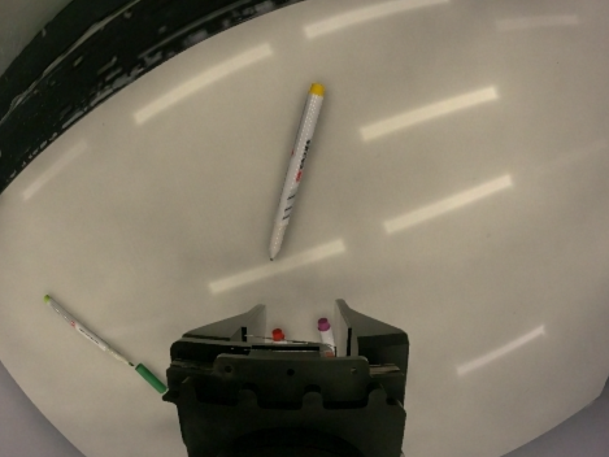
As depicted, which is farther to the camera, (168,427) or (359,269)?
(168,427)

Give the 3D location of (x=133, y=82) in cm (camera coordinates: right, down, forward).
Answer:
(-13.4, -11.4, 18.6)

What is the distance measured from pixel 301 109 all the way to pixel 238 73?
0.053 metres

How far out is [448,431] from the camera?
305 millimetres

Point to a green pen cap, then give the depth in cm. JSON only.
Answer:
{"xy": [151, 381], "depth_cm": 26.7}

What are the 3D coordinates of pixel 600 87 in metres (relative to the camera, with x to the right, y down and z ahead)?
(0.297, -0.141, 0.166)

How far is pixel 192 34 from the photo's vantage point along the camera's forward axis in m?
0.169

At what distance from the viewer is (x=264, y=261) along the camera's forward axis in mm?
229

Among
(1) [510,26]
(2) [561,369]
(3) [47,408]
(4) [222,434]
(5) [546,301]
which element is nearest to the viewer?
(4) [222,434]

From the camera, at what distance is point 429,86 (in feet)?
0.603

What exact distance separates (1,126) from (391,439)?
409mm

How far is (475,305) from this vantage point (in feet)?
0.784

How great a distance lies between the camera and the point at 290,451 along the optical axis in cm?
6.5

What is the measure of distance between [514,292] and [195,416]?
28.7cm

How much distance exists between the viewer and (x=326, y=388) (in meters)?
0.085

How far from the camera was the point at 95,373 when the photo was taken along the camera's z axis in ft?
0.948

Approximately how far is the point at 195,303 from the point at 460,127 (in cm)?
26.0

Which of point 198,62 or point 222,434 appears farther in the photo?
point 198,62
